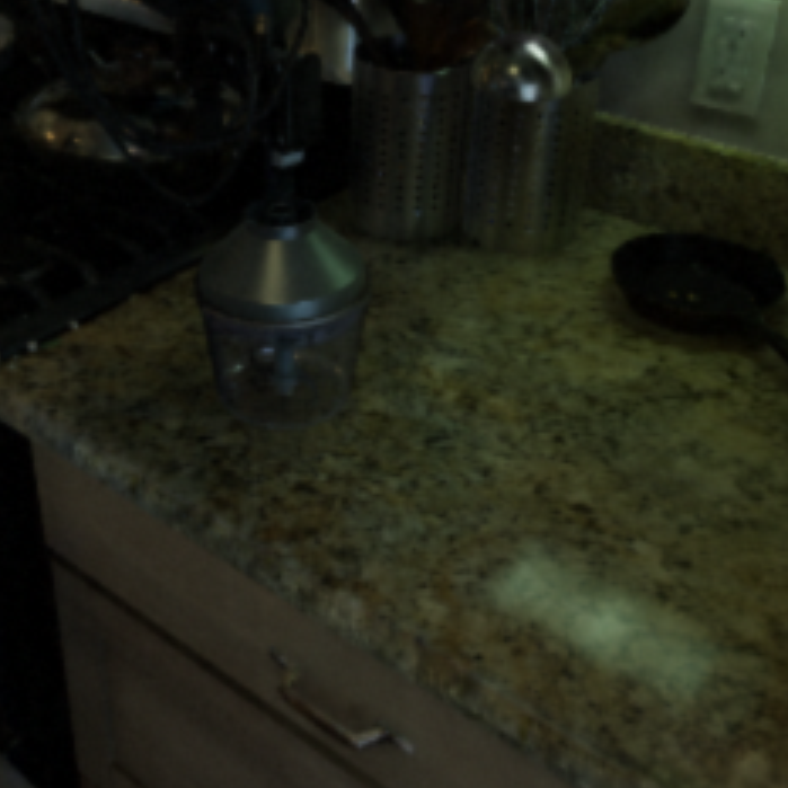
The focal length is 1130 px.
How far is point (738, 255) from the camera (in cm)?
109.2
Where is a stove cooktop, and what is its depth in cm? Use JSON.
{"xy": [197, 241], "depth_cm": 112.1}
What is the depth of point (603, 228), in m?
1.194
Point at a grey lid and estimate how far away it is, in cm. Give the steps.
Location: (282, 275)
Edges: (235, 324), (329, 230)
Span in the image = sqrt((329 - 235)^2 + (324 - 230)^2) = 133 px
Actual span ≈ 10.2 cm
Depth = focal length * actual span / span in the image = 1130 * 10.2 / 133 = 86.7 cm
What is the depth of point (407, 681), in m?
0.738
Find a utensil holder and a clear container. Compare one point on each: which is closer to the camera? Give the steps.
Utensil holder: at (383, 86), depth ≈ 108.5 cm
Clear container: at (255, 366), depth ≈ 84.0 cm
Comparison: 84.0 < 108.5
Closer to the camera: clear container
